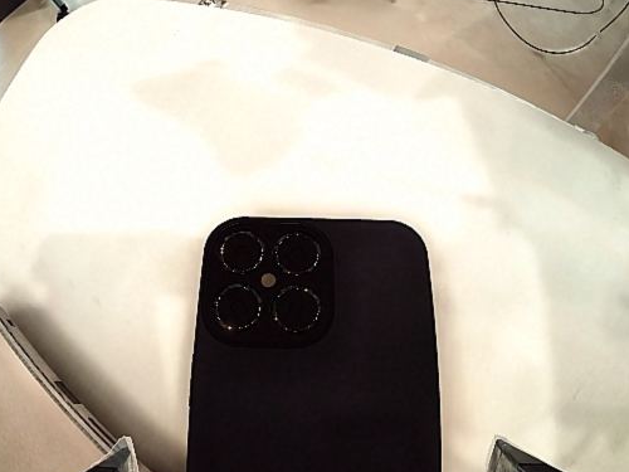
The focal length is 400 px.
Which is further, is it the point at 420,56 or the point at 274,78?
the point at 420,56

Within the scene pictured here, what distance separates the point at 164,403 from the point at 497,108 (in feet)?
0.638

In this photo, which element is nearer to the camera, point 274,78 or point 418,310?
point 418,310

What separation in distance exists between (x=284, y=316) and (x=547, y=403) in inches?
4.31

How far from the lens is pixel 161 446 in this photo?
5.13 inches

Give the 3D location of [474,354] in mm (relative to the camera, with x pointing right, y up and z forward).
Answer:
(61, -44, 137)

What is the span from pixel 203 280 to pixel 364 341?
5.7cm

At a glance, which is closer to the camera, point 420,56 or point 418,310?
point 418,310

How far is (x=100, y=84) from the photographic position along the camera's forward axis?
0.187 meters

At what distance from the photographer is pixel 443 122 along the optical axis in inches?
6.64

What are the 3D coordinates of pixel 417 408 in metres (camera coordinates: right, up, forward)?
(0.033, -0.054, 0.115)

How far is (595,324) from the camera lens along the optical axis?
0.451ft

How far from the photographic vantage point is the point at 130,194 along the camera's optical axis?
16.4 cm

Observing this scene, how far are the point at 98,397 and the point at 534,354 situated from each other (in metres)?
0.175

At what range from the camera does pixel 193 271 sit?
0.498ft

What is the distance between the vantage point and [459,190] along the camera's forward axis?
158mm

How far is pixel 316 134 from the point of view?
0.169 meters
